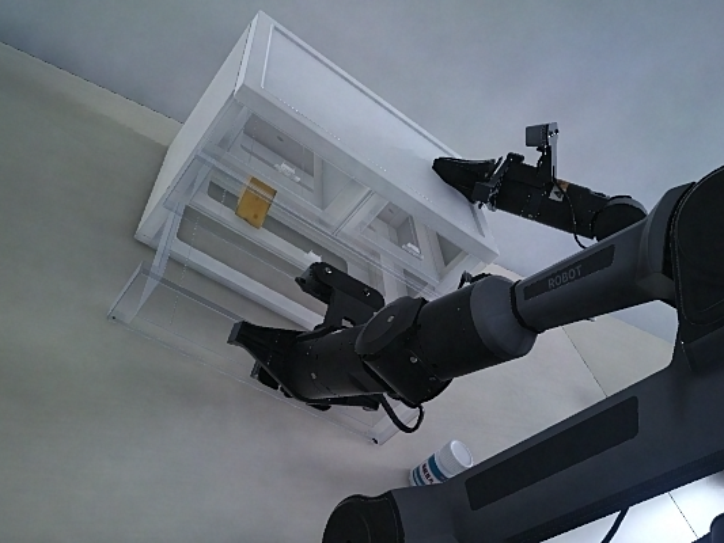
What's the camera depth reading for the surface at (x=611, y=227)? Use centimetres. -> ~73.8 cm.
Could you estimate how far the surface at (x=86, y=208) is from the camera? Use centimetres. -> ~71.3 cm.
is the camera less than 200 cm away from the surface at (x=360, y=105) -> Yes.
Compute the depth of the surface at (x=463, y=128) in camera coordinates. Use centimetres. -> ~115.4 cm.
Assess if the surface at (x=677, y=177) is at a larger distance from the camera than the surface at (x=534, y=37). -> Yes.
If you measured straight from the surface at (x=611, y=227) to the surface at (x=425, y=8) with a ruler, what would you get? Use centimetres. -> ~45.0 cm.
